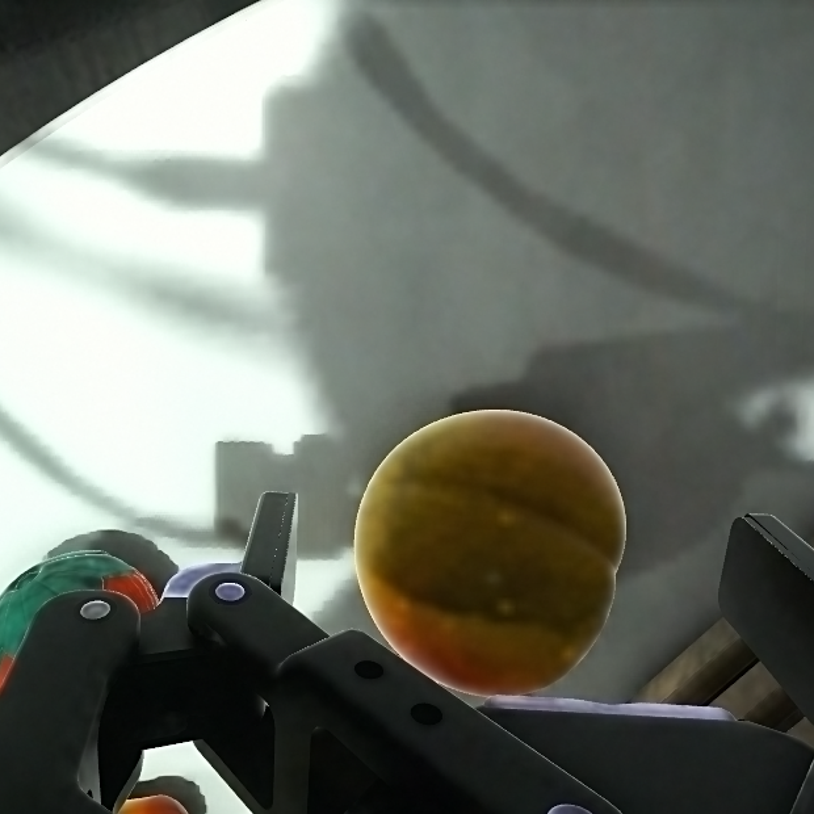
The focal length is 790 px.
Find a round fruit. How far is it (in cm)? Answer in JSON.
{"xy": [514, 540], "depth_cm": 14.5}
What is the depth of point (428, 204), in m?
0.183
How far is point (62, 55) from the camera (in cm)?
86.0
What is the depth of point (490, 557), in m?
0.145
